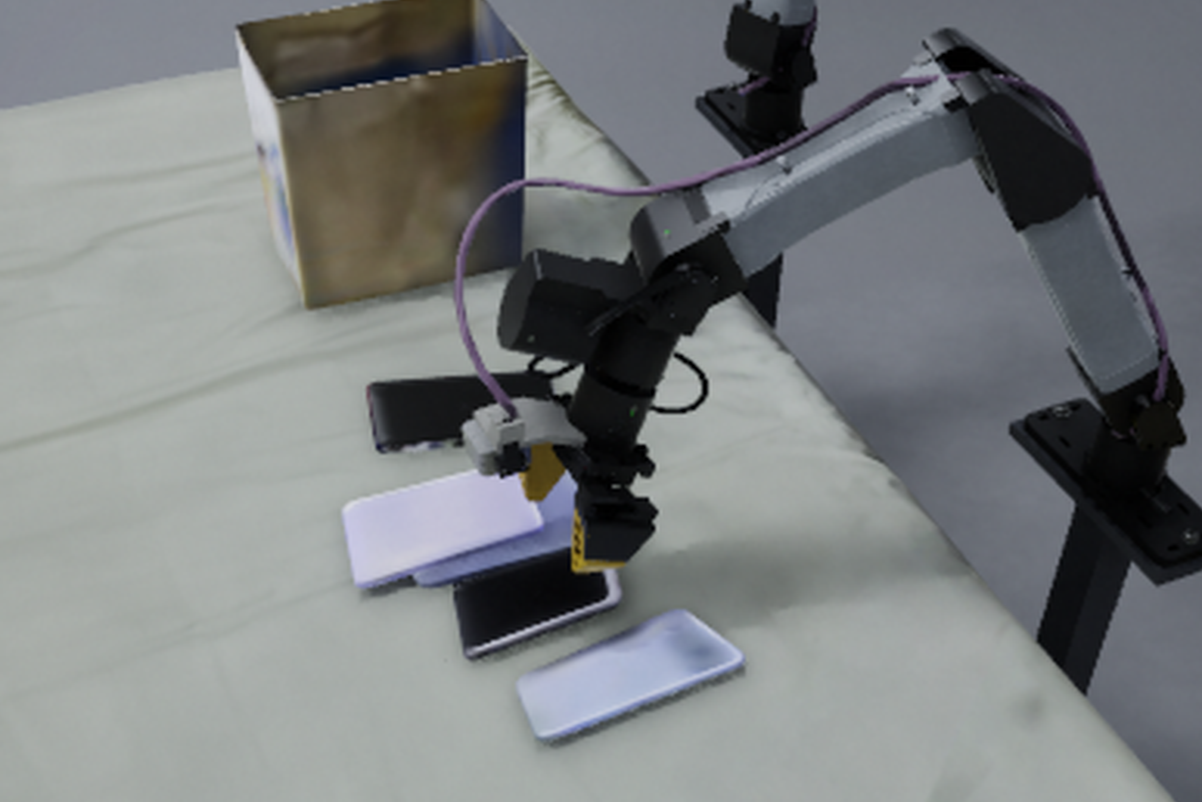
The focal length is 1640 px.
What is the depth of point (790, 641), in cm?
128.0
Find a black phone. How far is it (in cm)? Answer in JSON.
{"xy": [495, 623], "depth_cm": 127.3}
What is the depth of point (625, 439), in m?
1.212
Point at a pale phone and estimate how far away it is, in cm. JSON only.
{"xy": [569, 685], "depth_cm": 122.8}
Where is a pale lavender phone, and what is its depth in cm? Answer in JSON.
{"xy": [473, 502], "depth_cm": 135.9}
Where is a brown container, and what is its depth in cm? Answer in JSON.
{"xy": [408, 94], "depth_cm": 145.2}
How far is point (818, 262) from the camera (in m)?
2.449
